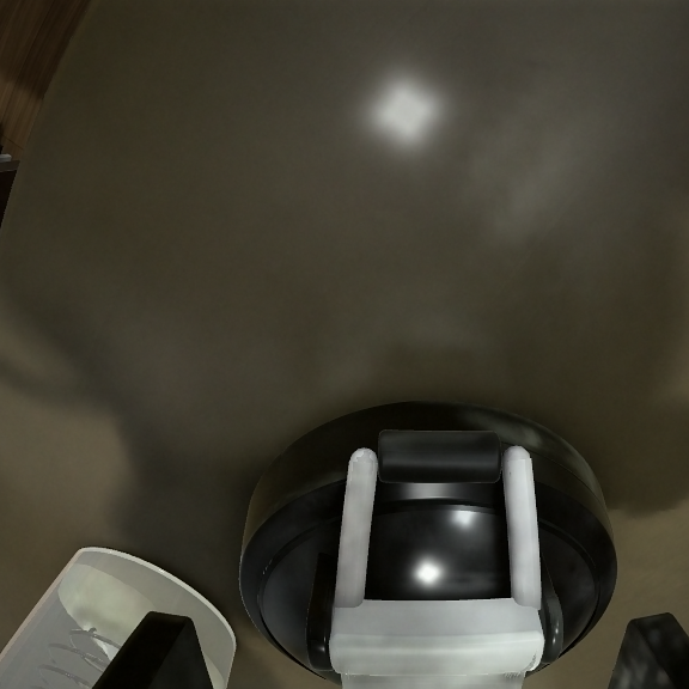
the bottle lid forward separation from fingertips along the gripper's axis (cm) = 1.4
forward reach from fingertips to the spot at pixel (109,145) (cm) = 2.4
distance, fingertips to the spot at pixel (310,529) (cm) = 3.1
vertical aim offset for the bottle lid, gripper frame (cm; count up as positive) = 0.3
lateral correction for the spot at pixel (109,145) = left
